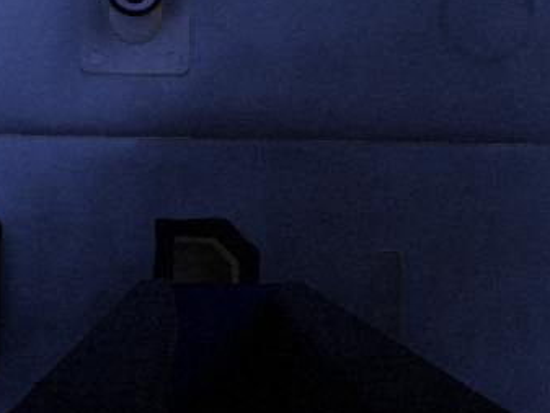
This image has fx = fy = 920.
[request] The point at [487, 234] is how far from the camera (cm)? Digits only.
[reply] 14.4
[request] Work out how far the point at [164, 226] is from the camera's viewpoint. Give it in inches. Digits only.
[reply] 5.4
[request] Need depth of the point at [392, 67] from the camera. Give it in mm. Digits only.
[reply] 154
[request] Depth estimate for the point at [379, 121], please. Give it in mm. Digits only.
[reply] 153
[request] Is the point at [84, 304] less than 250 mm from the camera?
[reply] yes
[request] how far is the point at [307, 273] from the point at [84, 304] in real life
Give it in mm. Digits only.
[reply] 34
